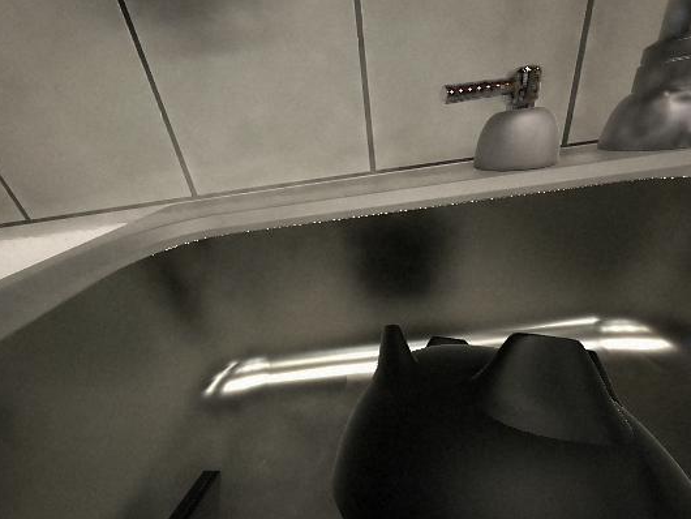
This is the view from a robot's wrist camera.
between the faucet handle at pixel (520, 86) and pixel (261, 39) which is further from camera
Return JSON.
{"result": "pixel (261, 39)"}
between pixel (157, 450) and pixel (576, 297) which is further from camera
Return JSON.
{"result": "pixel (576, 297)"}
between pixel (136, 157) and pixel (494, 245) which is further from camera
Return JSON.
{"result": "pixel (136, 157)"}
